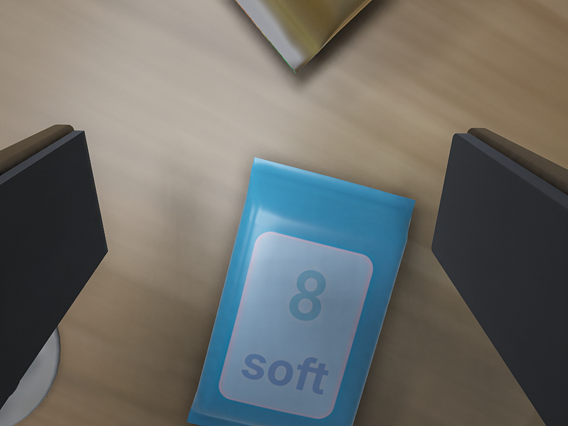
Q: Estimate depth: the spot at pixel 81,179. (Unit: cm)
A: 8 cm.
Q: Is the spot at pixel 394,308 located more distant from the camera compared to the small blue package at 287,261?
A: Yes.
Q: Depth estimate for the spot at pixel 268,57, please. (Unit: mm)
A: 142 mm.
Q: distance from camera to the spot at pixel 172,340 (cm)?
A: 15 cm.
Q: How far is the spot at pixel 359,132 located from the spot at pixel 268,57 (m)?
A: 0.04 m.
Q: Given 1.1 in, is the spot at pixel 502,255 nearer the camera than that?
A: No.
